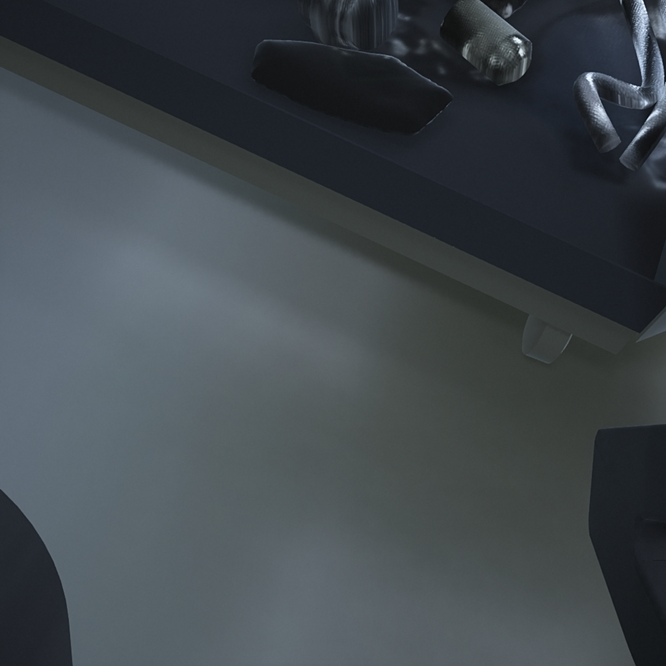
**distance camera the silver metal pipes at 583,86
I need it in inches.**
Its depth is about 20.9 inches.

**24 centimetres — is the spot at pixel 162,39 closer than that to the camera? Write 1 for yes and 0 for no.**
0

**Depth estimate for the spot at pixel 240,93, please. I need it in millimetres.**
Depth: 471 millimetres.

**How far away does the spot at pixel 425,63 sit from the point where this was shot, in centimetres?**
Somewhere near 59.6 centimetres.

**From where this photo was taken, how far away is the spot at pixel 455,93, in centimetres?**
Depth: 58.3 centimetres.

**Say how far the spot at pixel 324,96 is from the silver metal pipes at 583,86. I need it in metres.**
About 0.174 metres, straight-line.

